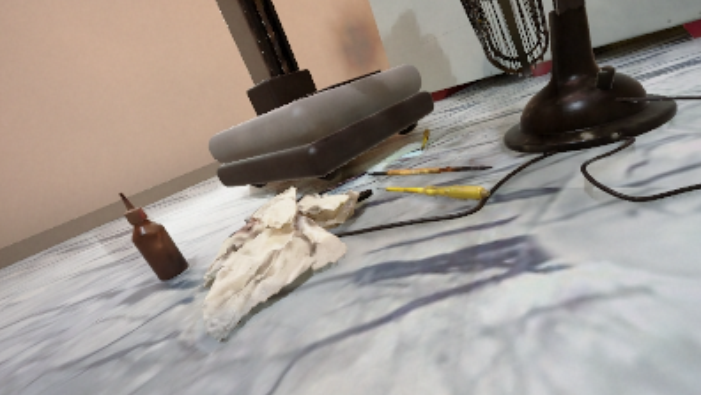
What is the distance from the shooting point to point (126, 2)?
65.59 inches

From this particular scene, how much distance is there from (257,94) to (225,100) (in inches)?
44.29

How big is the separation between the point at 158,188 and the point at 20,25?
31.45 inches

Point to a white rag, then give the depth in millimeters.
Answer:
(280, 254), 391 millimeters

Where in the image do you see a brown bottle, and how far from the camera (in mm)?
(153, 245), 518 mm

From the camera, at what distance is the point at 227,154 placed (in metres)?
0.879

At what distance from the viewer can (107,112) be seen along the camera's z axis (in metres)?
1.630

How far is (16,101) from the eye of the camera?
146.6 cm

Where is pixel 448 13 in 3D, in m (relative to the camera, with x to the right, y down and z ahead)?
(0.383, -0.704, 1.193)

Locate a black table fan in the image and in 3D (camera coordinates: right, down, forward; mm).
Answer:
(592, 105), at (328, -125, 397)

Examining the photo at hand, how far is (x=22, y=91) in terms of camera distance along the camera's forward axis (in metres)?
1.474

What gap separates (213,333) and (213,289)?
7.4 centimetres

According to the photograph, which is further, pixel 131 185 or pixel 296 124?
pixel 131 185

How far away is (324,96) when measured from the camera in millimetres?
668

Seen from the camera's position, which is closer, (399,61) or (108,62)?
(399,61)

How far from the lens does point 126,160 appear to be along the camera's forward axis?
5.490 ft

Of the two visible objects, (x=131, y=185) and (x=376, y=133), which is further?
(x=131, y=185)

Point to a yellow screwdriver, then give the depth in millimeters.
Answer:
(471, 195), 372 millimeters

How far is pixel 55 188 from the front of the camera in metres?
1.534

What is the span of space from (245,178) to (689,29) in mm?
1221

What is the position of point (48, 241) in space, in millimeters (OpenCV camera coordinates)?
(-1291, 195, 1520)
